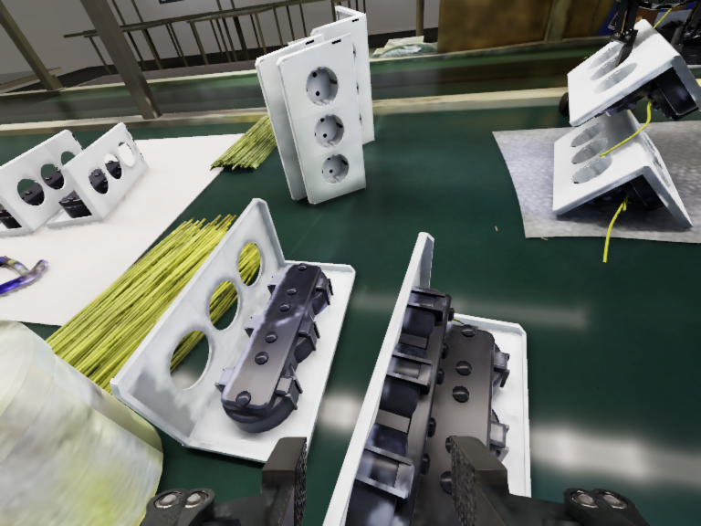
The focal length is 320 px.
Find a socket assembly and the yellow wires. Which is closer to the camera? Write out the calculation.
Socket assembly: at (254, 391), depth ≈ 21.2 cm
Yellow wires: at (249, 149), depth ≈ 56.3 cm
Depths: 21.2 < 56.3
Closer: socket assembly
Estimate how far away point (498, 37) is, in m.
0.919
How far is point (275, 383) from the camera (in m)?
0.214
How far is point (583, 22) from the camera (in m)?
0.869
